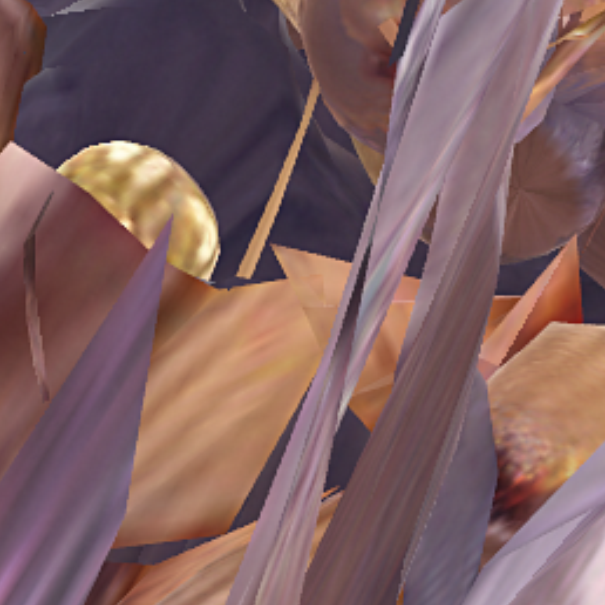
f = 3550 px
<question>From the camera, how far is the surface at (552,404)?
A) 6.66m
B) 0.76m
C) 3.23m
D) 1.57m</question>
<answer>B</answer>
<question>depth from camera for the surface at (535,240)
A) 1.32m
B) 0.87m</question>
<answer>B</answer>
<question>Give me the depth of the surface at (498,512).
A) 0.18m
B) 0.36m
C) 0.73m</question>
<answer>C</answer>
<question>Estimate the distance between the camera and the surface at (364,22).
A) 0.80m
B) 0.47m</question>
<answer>A</answer>
